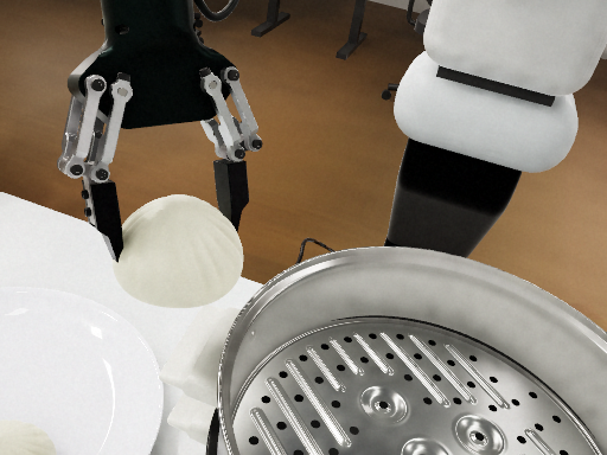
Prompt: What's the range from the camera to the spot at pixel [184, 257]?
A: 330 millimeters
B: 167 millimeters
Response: A: 330 millimeters

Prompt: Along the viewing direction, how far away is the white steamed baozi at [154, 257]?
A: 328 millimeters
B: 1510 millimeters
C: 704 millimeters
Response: A: 328 millimeters

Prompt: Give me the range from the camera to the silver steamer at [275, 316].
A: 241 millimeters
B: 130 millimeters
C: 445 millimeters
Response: C: 445 millimeters

